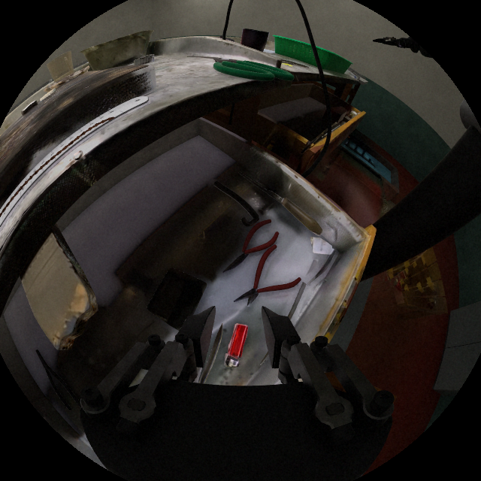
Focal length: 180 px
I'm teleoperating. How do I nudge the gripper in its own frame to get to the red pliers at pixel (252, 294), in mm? 22 mm right, 42 mm down and 149 mm forward
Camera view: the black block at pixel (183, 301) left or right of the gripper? Left
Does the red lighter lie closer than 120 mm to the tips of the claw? No
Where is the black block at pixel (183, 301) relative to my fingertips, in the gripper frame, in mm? 85 mm left, 43 mm down and 114 mm forward
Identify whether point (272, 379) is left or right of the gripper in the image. Right
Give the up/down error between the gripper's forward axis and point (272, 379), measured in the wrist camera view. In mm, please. 128 mm down
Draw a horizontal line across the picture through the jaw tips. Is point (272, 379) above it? No
